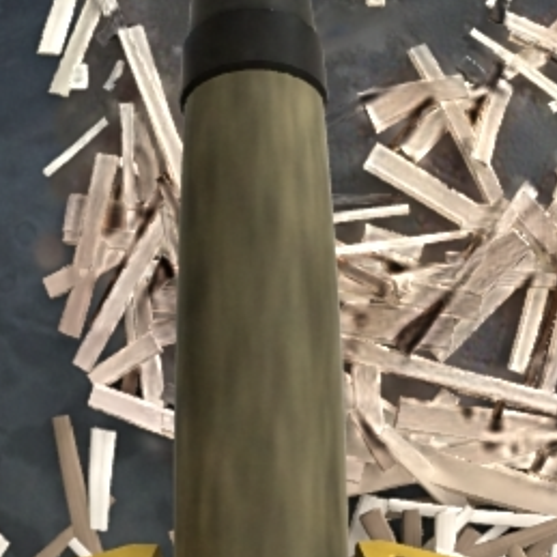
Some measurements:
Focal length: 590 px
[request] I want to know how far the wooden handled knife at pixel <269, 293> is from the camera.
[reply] 83 millimeters
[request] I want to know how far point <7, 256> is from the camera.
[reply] 211 millimeters
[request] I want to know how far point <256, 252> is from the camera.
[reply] 84 millimeters
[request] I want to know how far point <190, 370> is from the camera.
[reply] 83 millimeters
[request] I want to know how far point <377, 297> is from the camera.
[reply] 203 millimeters
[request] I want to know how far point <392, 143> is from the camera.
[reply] 212 millimeters
